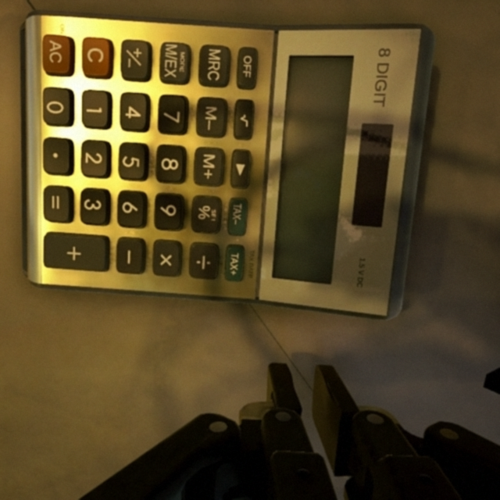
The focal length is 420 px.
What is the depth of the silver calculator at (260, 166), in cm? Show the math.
Actual size ≈ 14.5 cm
Edges: (21, 157), (418, 172)
Size in pixels = √((418 − 21)² + (172 − 157)²) = 397 px
Depth = focal length × actual size ÷ size in pixels = 420 × 14.5 ÷ 397 = 15.3 cm
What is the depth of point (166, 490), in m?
0.090
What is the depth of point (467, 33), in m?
0.167
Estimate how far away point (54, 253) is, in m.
0.161
